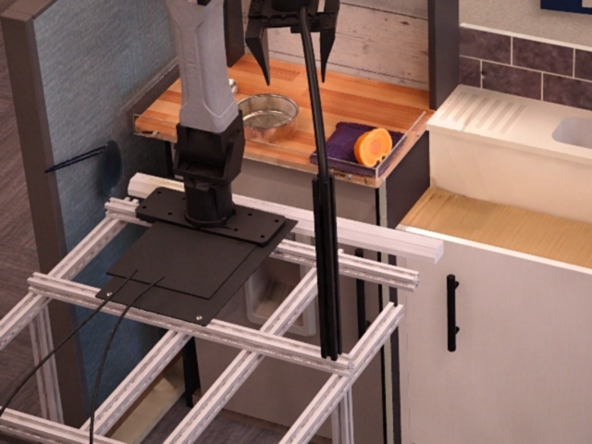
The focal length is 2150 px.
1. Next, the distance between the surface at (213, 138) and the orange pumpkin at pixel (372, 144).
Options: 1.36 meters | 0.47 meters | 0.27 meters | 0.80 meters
0.27 meters
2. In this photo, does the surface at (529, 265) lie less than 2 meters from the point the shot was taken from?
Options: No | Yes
No
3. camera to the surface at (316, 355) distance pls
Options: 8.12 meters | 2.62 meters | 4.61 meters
2.62 meters
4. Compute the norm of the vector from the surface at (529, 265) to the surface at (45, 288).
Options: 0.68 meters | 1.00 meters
0.68 meters
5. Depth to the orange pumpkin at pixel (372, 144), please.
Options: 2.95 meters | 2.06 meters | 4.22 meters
2.95 meters
